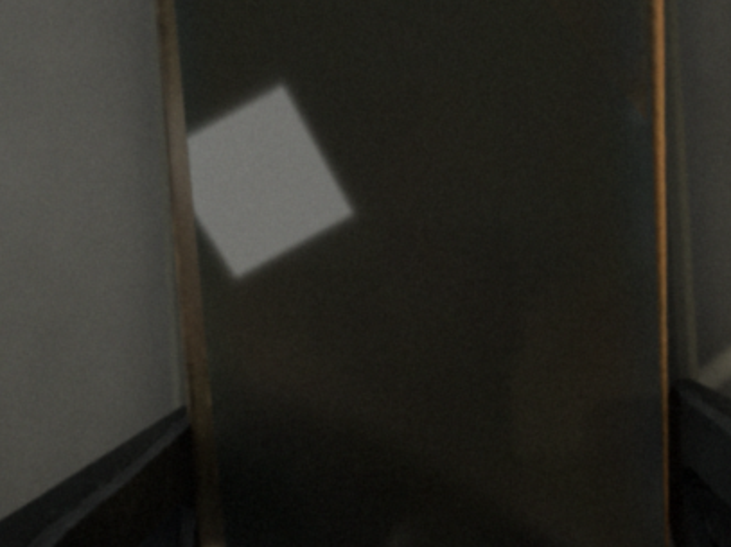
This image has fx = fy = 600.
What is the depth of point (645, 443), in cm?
8.7
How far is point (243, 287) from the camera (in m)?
0.086
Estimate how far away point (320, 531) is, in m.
0.088
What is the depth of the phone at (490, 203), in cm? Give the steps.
Real size ≈ 7.0 cm
Opposite edges: (170, 207), (664, 202)
Size in pixels = √((664 - 170)² + (207 - 202)²) = 494 px
Depth = focal length · real size / size in pixels = 600 · 7.0 / 494 = 8.5 cm
